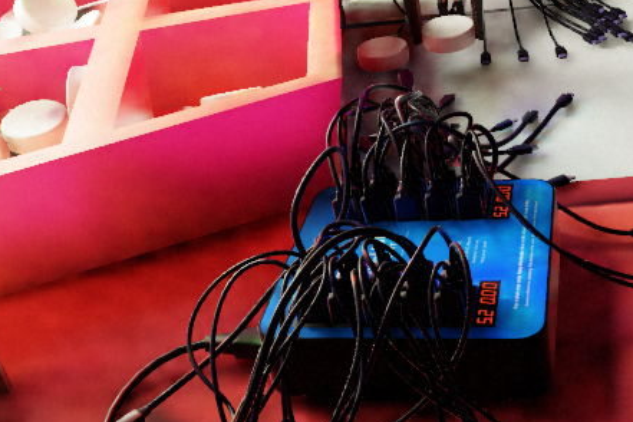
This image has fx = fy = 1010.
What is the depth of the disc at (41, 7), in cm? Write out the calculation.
Physical size ≈ 5.1 cm
Opposite edges: (14, 7), (77, 7)
Size in the image = 77 - 14 = 63 px
Depth = focal length · physical size / size in the image = 1010 · 5.1 / 63 = 81.8 cm
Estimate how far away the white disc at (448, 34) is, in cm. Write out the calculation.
Physical size ≈ 4.7 cm
Opposite edges: (422, 34), (474, 34)
Size in the image = 474 - 422 = 52 px
Depth = focal length · physical size / size in the image = 1010 · 4.7 / 52 = 91.3 cm
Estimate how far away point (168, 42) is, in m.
0.790
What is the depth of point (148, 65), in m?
0.797
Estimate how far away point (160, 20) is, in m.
0.789
